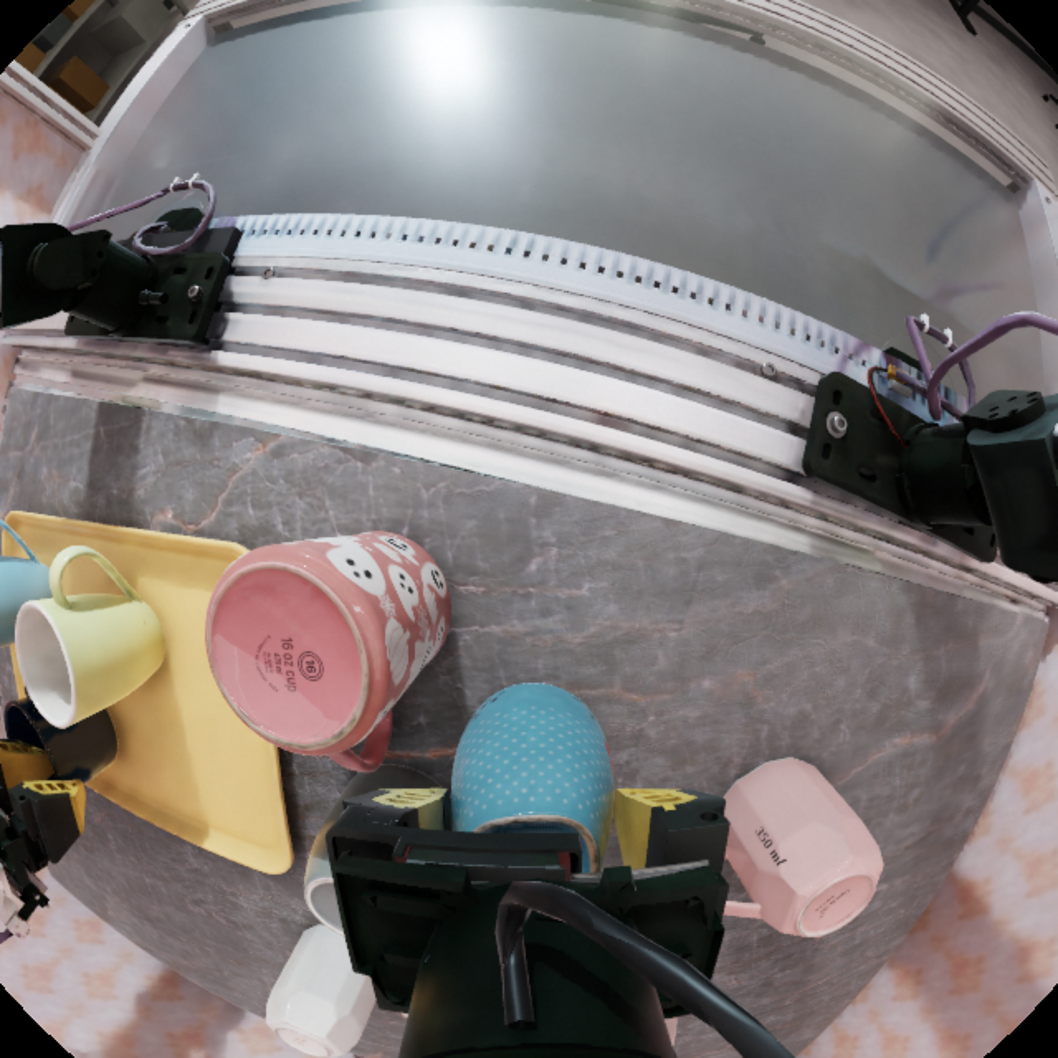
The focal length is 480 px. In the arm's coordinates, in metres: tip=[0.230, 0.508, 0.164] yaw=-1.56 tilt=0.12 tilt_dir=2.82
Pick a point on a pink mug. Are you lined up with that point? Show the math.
Pink mug: pixel (774, 855)
Going straight down, the gripper lands at: (537, 725)
Offset right in the image ≈ 0.131 m
Offset up in the image ≈ -0.055 m
Image right, in the arm's axes = (cos(yaw), sin(yaw)) = (cos(-1.56), sin(-1.56)) = (0.011, -1.000)
Image up, in the arm's axes = (-sin(yaw), cos(yaw)) = (1.000, 0.011)
Move = offset right · image right + offset up · image up = 0.131 · (0.011, -1.000) + (-0.055) · (1.000, 0.011) = (-0.054, -0.132) m
New position = tip + move = (0.230, 0.508) + (-0.054, -0.132) = (0.176, 0.376) m
Length of the move = √((-0.054)² + (-0.132)²) = 0.143 m
Lined up (within 0.02 m)? 0.143 ≥ 0.02, so no
